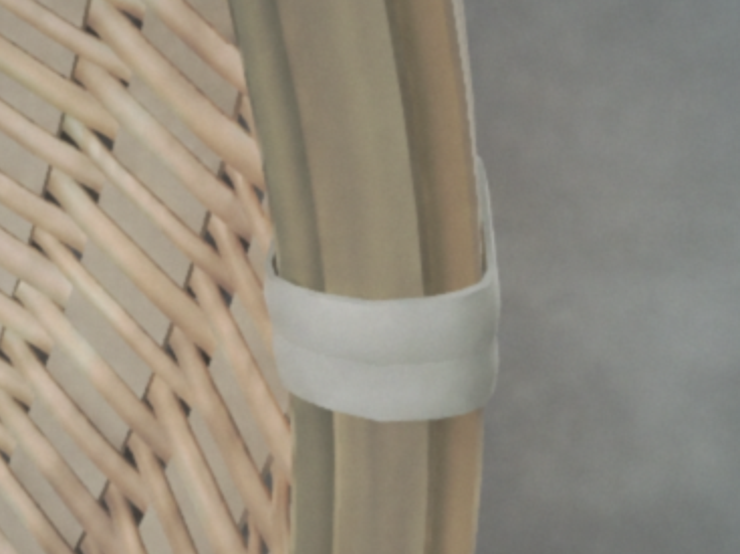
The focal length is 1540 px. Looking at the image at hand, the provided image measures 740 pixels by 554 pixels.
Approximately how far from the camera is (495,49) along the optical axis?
150 millimetres

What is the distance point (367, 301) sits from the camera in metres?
0.068

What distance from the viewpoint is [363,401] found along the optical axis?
0.230 ft

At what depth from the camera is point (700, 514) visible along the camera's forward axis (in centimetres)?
16.9

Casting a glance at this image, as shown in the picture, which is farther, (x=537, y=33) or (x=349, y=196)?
(x=537, y=33)

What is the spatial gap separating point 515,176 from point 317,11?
0.099m

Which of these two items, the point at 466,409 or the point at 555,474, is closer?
the point at 466,409

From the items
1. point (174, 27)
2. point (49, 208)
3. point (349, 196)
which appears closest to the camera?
point (349, 196)

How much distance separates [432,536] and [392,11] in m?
0.028

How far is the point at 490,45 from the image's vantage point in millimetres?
150

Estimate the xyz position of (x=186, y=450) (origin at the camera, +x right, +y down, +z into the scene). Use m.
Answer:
(-0.018, 0.017, 0.148)

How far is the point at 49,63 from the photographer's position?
152mm

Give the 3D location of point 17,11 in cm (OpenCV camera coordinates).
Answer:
(-3.5, -2.6, 15.0)

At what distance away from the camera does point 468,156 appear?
0.217 feet

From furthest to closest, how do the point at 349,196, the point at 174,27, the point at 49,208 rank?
the point at 49,208, the point at 174,27, the point at 349,196

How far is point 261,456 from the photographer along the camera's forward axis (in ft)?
0.447

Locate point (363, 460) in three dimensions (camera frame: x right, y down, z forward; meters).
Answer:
(0.000, 0.009, 0.073)

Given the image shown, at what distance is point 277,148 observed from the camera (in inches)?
2.62

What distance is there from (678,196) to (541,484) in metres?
0.036

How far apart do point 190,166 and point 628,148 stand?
0.044m

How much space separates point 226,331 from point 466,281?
0.074 metres

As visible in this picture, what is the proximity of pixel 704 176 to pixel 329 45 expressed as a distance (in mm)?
100

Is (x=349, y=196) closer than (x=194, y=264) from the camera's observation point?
Yes
